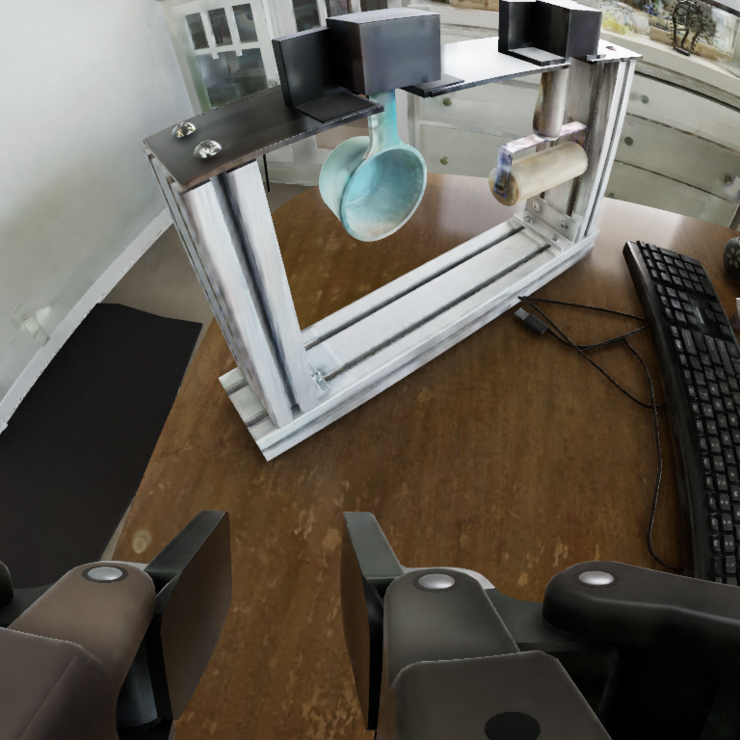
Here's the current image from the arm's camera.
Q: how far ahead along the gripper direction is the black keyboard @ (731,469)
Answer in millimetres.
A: 188 mm
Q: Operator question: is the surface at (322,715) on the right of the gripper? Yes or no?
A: Yes
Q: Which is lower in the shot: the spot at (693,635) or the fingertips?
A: The spot at (693,635)
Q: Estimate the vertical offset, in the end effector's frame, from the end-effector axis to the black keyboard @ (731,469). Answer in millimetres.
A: Down: 41 mm
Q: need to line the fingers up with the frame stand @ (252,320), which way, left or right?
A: Left
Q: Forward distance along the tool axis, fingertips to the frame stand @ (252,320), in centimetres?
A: 16.8 cm
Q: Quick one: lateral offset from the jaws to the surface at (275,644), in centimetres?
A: Left: 2.2 cm
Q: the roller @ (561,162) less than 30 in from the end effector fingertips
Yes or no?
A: Yes
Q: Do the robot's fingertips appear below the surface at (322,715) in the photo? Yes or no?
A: No
